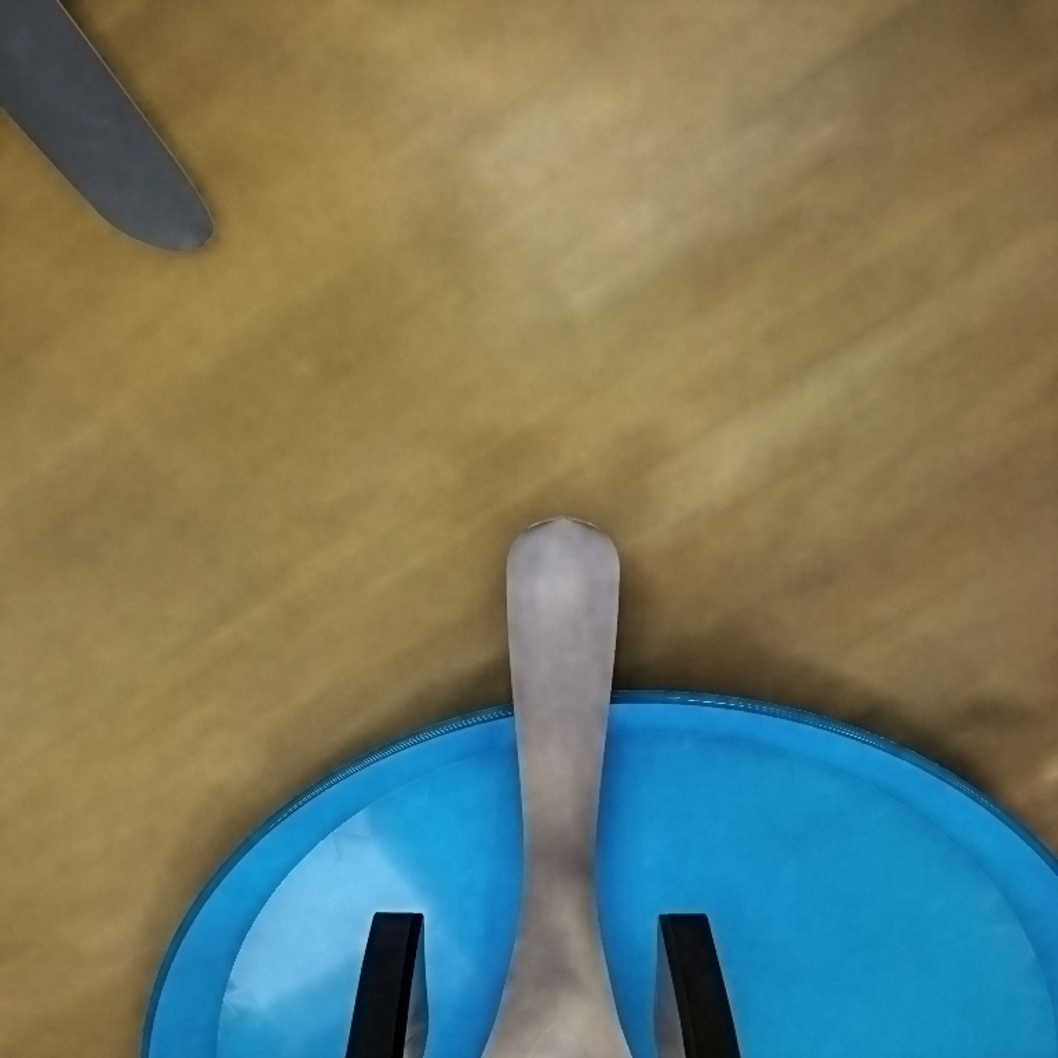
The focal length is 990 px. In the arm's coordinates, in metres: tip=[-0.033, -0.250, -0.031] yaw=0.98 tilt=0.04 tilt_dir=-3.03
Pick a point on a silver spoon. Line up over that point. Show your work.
Silver spoon: at (550, 933)
Where the gripper would land: (539, 880)
Error right in the picture: about 0.002 m
Error up in the picture: about -0.013 m
Picture right, in the arm's axes = (cos(yaw), sin(yaw)) = (cos(0.98), sin(0.98)) = (0.557, 0.830)
Picture up, in the arm's axes = (-sin(yaw), cos(yaw)) = (-0.830, 0.557)
Move = error right * picture right + error up * picture up = 0.002 * (0.557, 0.830) + (-0.013) * (-0.830, 0.557) = (0.012, -0.006) m
Target = tip + move = (-0.033, -0.250) + (0.012, -0.006) = (-0.021, -0.256) m
Distance to move = sqrt(0.012^2 + (-0.006)^2) = 0.013 m
Lined up before the move (within 0.02 m)? 0.013 < 0.02, so yes
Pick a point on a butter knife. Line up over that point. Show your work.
Butter knife: at (66, 121)
Where the gripper would land: (539, 880)
Error right in the picture: about -0.066 m
Error up in the picture: about 0.113 m
Picture right, in the arm's axes = (cos(yaw), sin(yaw)) = (cos(0.98), sin(0.98)) = (0.557, 0.830)
Picture up, in the arm's axes = (-sin(yaw), cos(yaw)) = (-0.830, 0.557)
Move = error right * picture right + error up * picture up = -0.066 * (0.557, 0.830) + 0.113 * (-0.830, 0.557) = (-0.131, 0.008) m
Target = tip + move = (-0.033, -0.250) + (-0.131, 0.008) = (-0.164, -0.242) m
Distance to move = sqrt((-0.131)^2 + 0.008^2) = 0.131 m
Lined up before the move (within 0.02 m)? 0.131 >= 0.02, so no
